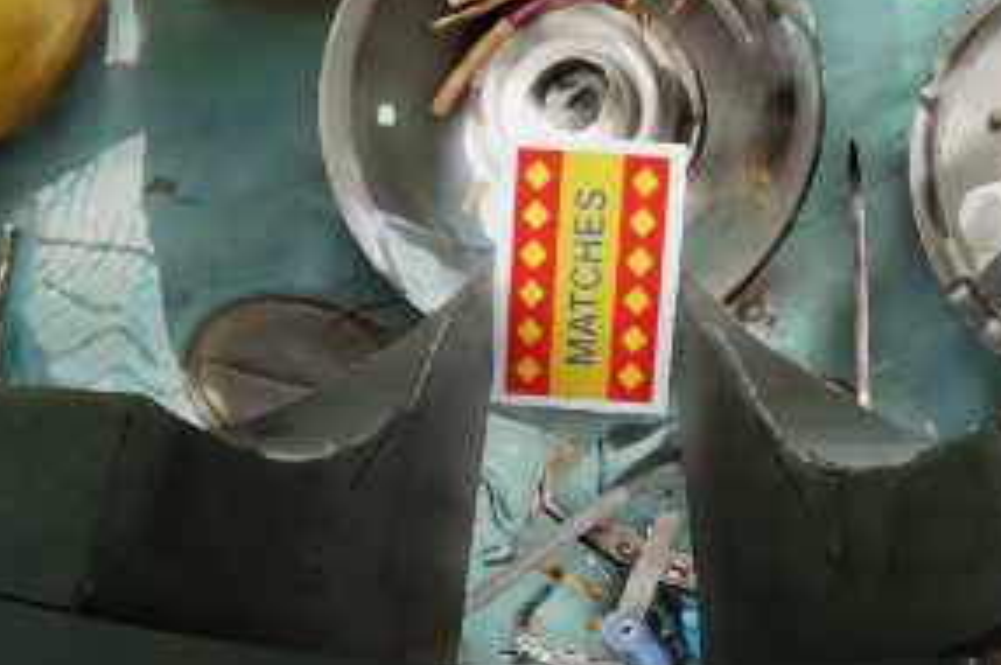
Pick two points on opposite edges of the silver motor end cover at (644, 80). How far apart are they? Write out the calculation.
Physical span: about 13.6 cm
Opposite edges: (319, 88), (825, 76)
Apparent span = sqrt((825 - 319)^2 + (88 - 76)^2) = 506 px
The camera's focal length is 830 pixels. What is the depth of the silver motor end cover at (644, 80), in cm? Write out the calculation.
Distance from the camera = focal length * physical span / apparent span = 830 * 13.6 / 506 = 22.3 cm
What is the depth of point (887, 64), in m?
0.238
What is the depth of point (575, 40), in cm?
21.7
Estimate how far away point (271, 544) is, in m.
0.052
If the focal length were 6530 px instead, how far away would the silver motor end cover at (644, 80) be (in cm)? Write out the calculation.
Distance from the camera = focal length * physical span / apparent span = 6530 * 13.6 / 506 = 175.5 cm
